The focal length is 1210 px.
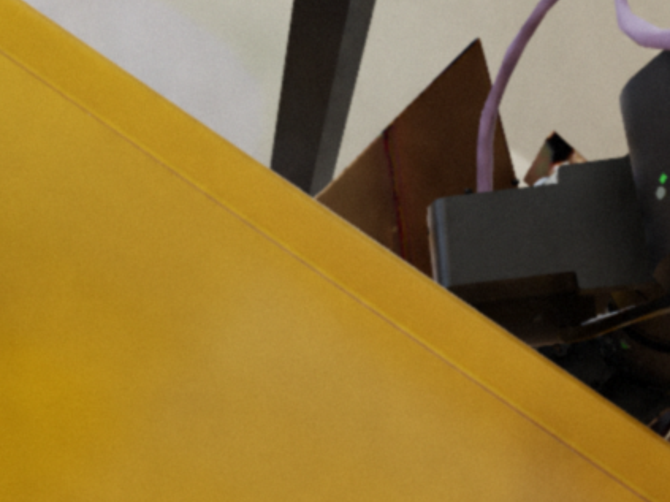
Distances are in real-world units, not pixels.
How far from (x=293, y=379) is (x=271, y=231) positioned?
0.049 meters

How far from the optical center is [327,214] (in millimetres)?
386

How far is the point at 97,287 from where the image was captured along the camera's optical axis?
0.363 m

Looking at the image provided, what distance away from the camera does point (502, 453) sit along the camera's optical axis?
356mm

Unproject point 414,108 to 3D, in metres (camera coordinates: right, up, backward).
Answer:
(0.039, 0.070, -0.595)

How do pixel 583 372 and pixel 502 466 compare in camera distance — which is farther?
pixel 583 372

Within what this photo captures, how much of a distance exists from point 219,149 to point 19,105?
66 millimetres

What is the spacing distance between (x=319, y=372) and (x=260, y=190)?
0.064 metres

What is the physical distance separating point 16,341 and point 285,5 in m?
1.013

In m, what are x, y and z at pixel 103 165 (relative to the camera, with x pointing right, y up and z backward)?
(-0.073, 0.027, -0.381)

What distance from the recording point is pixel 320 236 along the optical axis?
0.382 meters

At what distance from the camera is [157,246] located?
0.371m

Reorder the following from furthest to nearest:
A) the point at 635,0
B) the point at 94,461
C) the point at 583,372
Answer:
the point at 635,0 > the point at 583,372 > the point at 94,461

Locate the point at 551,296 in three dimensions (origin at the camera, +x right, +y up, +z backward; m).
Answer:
(0.081, -0.017, -0.455)

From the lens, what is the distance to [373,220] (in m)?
0.599

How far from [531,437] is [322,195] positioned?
234mm

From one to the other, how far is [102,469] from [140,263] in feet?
0.213

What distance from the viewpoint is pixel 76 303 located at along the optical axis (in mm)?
361

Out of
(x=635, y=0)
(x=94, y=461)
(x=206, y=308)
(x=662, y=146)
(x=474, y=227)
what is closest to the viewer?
(x=94, y=461)

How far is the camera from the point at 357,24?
842mm

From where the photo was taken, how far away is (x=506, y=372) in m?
0.369

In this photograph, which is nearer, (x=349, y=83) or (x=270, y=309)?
(x=270, y=309)

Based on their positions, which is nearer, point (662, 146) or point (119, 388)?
point (119, 388)
